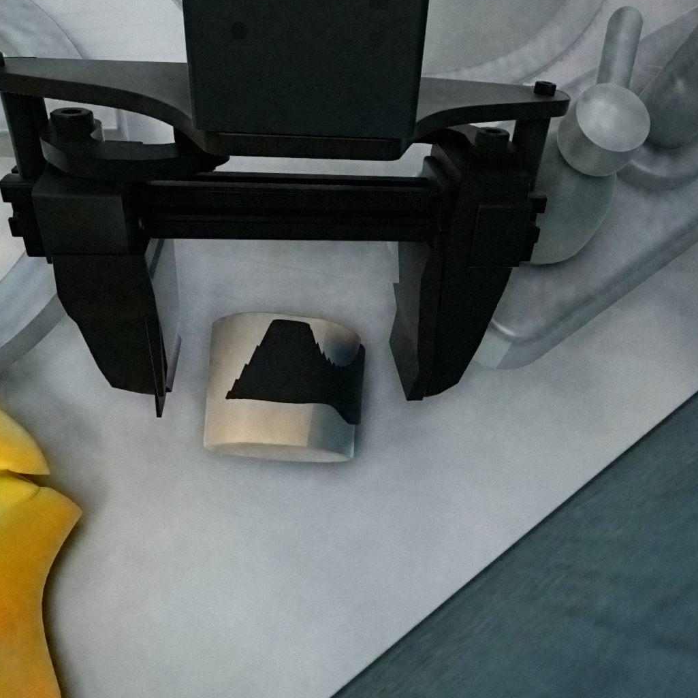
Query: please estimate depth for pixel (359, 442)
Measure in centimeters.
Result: 16.1 cm.
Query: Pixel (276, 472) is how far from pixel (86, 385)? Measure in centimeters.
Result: 5.1 cm.
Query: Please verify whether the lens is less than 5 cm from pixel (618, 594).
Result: No.
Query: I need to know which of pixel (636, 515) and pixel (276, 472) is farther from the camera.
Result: Pixel (276, 472).
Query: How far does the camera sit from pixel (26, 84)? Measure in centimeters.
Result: 9.9 cm.
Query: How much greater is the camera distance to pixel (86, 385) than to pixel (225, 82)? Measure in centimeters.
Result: 8.3 cm.
